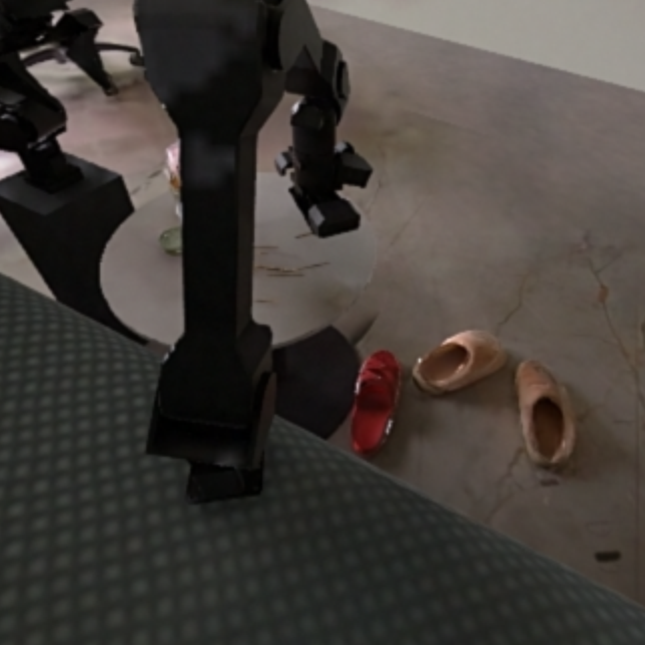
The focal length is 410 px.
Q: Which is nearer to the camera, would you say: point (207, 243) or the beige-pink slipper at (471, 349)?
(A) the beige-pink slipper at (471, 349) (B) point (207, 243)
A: B
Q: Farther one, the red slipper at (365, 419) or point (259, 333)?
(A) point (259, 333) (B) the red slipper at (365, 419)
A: B
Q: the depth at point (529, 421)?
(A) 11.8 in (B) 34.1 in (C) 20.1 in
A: B
